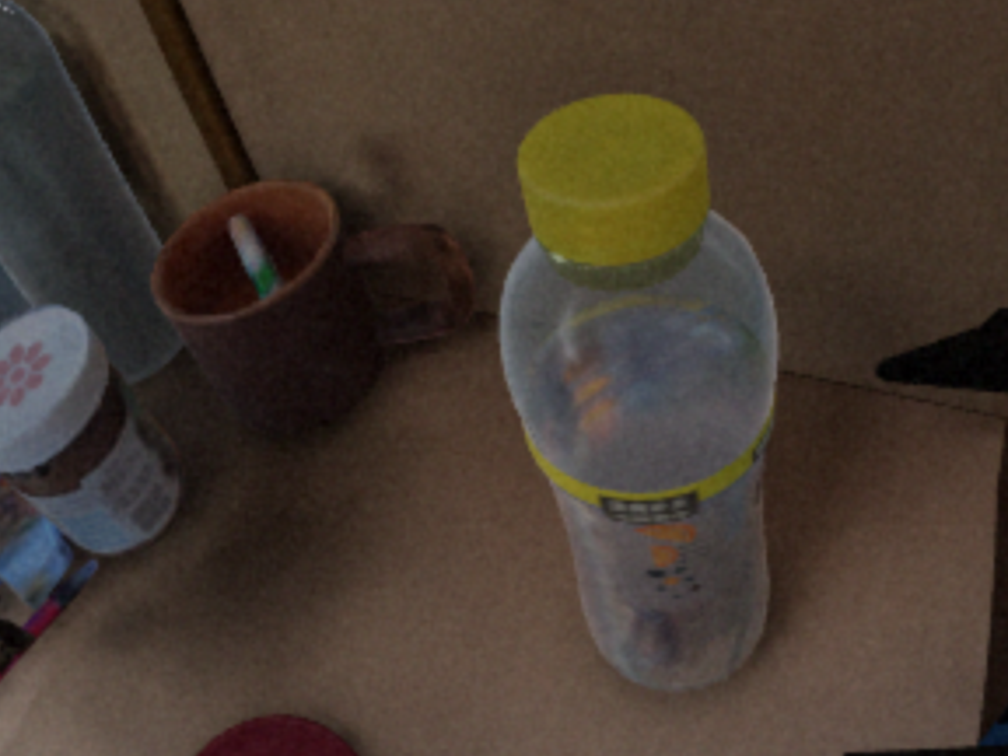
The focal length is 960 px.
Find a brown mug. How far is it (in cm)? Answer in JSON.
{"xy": [334, 344], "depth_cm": 43.0}
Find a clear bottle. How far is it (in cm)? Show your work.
Location: (656, 481)
Edge pixels: (546, 473), (769, 437)
Apparent size = √((769 − 546)² + (473 − 437)²) = 226 px
Actual size ≈ 5.9 cm
Distance from the camera = focal length × actual size ÷ apparent size = 960 × 5.9 ÷ 226 = 25.1 cm
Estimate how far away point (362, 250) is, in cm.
41.9
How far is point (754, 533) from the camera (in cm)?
29.2
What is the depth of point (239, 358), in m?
0.410
